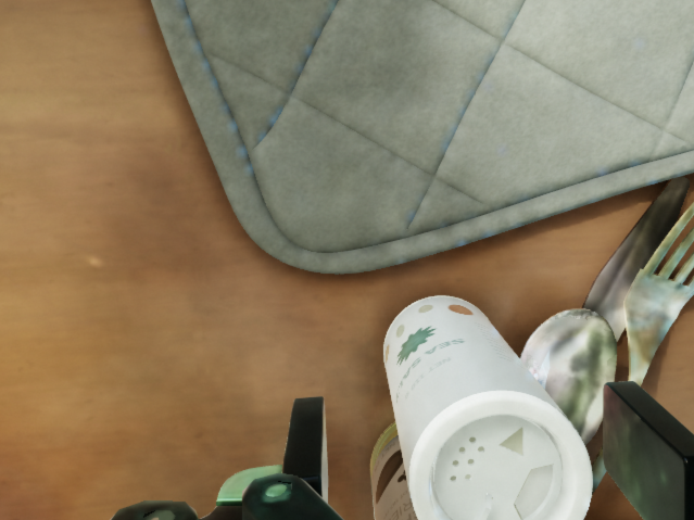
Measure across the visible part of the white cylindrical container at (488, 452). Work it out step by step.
True span: about 3.9 cm
Edge pixels: (408, 488), (539, 383)
Span in the image = sqrt((539 - 408)^2 + (488 - 383)^2) = 168 px
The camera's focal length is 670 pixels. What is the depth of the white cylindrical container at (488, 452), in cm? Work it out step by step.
Depth = focal length * true span / span in the image = 670 * 3.9 / 168 = 15.6 cm
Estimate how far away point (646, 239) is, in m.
0.23
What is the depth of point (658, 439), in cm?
13.1
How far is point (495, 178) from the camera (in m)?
0.23
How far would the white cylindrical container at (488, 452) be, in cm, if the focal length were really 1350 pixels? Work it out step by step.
Depth = focal length * true span / span in the image = 1350 * 3.9 / 168 = 31.3 cm
